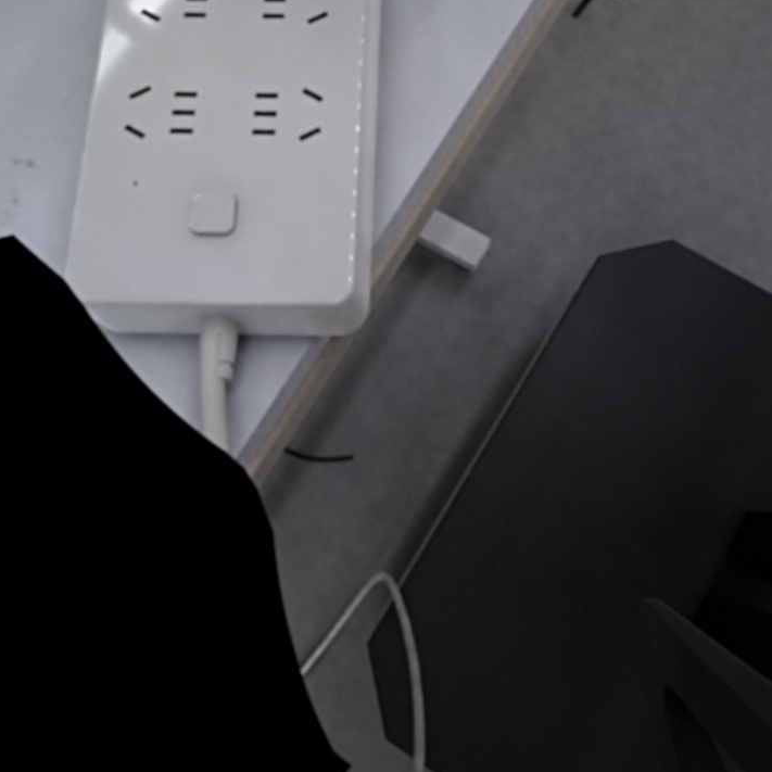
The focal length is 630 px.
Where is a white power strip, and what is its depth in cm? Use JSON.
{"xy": [255, 8], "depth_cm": 20.2}
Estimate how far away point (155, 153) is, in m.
0.19
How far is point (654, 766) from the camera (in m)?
0.60
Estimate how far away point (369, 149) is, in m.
0.21
